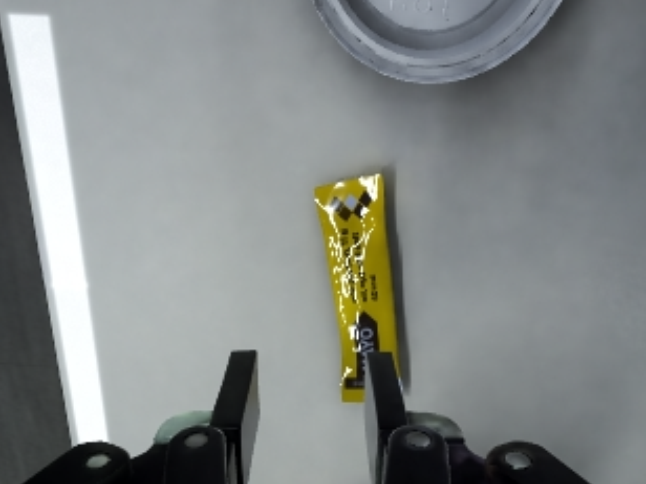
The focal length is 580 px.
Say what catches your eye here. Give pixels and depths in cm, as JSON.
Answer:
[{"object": "yellow packet", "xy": [359, 218], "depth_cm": 24.8}]

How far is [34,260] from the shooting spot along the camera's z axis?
121.2cm

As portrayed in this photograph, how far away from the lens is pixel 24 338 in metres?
1.274

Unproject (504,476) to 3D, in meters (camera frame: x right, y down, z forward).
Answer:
(0.034, 0.044, 0.105)

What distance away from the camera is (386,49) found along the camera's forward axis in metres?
0.213

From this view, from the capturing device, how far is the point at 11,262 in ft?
3.991

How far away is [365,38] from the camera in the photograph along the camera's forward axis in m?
0.212

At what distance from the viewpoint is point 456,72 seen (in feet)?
0.708

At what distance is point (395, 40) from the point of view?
225 millimetres

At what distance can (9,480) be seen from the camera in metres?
1.412

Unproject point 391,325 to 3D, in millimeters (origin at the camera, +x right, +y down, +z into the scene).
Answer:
(31, 39, 261)
